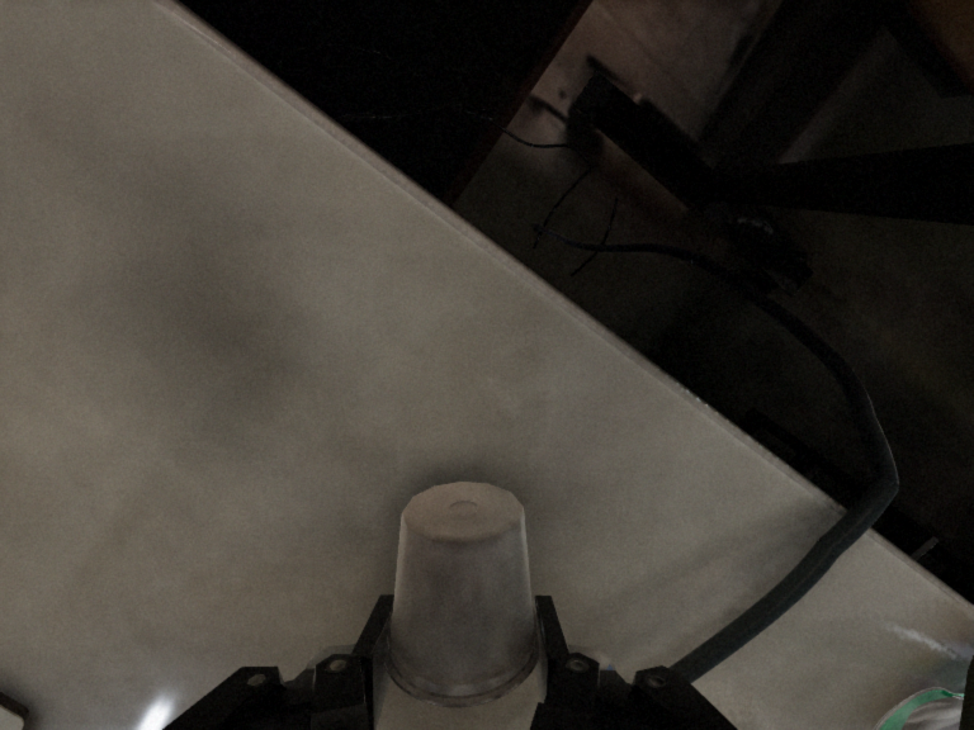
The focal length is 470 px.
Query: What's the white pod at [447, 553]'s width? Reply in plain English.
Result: About 1.6 inches, judging by the image.
